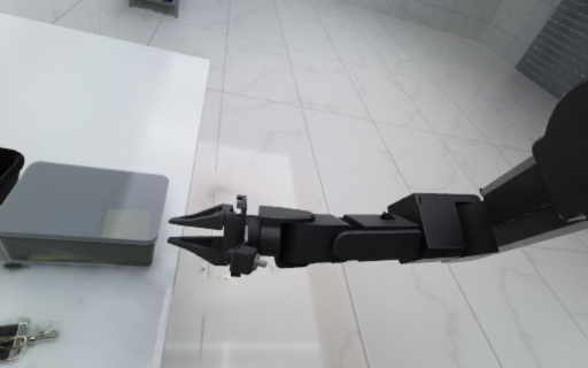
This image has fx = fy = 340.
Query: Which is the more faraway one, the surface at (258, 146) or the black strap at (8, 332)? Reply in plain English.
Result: From the camera's viewpoint, the farther of the surface at (258, 146) and the black strap at (8, 332) is the surface at (258, 146).
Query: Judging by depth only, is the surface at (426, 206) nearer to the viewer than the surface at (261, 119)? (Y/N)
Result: Y
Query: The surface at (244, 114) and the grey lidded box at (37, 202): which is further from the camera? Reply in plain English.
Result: Of the two, the surface at (244, 114) and the grey lidded box at (37, 202), the farther is the surface at (244, 114).
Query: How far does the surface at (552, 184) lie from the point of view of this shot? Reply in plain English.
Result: The surface at (552, 184) sits 319 mm from the camera.
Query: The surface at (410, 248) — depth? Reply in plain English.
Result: The surface at (410, 248) is at a depth of 524 mm.
